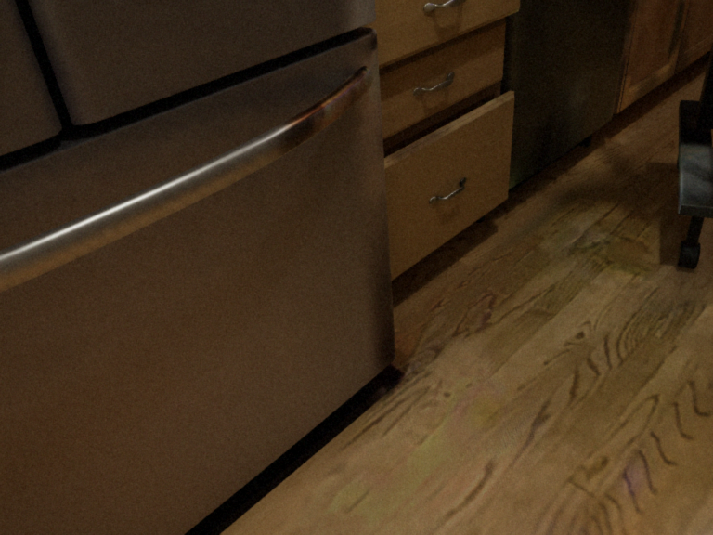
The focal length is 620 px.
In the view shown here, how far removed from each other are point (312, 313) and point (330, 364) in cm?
12.6

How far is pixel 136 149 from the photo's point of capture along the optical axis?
64.4 cm

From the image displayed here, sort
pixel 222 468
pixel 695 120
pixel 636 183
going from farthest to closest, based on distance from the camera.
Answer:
pixel 636 183
pixel 695 120
pixel 222 468

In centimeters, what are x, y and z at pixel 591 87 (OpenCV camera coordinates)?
(65.0, -49.6, 171.9)

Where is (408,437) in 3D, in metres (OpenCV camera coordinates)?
(0.092, 0.302, 1.111)

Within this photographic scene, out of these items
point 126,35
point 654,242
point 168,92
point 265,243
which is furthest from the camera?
point 654,242

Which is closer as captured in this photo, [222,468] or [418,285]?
[222,468]

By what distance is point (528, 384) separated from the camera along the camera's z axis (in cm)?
118.9

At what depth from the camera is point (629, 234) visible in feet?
5.16

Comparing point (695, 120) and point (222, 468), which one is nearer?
point (222, 468)

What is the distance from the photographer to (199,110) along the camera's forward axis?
682 mm

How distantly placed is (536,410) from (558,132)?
84.8 cm

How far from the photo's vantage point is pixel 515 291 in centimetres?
142.4

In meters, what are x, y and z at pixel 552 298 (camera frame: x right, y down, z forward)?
(0.439, 0.070, 1.392)

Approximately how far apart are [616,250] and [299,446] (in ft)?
3.02

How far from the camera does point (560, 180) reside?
6.000 ft

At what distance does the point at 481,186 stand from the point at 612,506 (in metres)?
0.73

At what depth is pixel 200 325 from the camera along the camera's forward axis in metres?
0.79

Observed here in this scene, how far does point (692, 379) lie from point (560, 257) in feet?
1.45

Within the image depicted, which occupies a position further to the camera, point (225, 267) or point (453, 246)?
point (453, 246)

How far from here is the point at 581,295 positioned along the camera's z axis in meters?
1.39

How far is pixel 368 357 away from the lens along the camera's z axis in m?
1.11

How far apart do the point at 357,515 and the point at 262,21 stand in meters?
0.74
